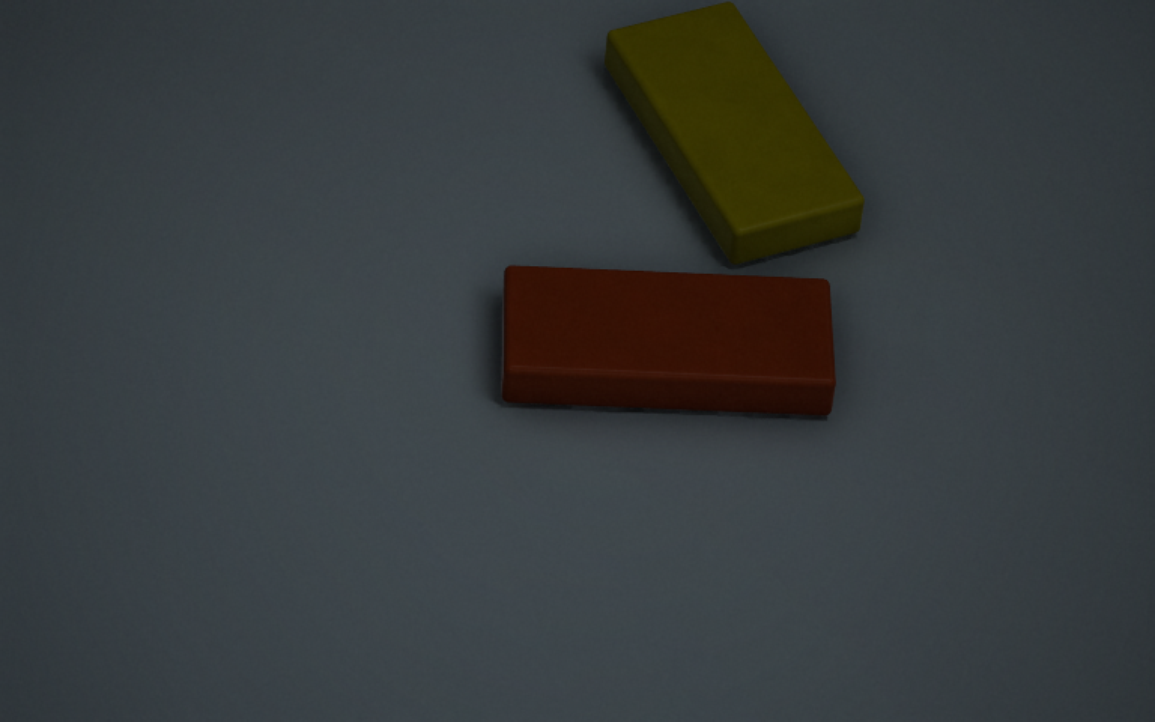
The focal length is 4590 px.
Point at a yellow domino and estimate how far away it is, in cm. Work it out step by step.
Location: (721, 83)
Edge pixels: (672, 170), (793, 93)
Apparent size = √((793 − 672)² + (170 − 93)²) = 143 px
Real size ≈ 2.1 cm
Distance = focal length × real size ÷ apparent size = 4590 × 2.1 ÷ 143 = 67.4 cm
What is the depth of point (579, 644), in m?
0.567
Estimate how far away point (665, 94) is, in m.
0.627
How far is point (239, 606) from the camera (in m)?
0.567
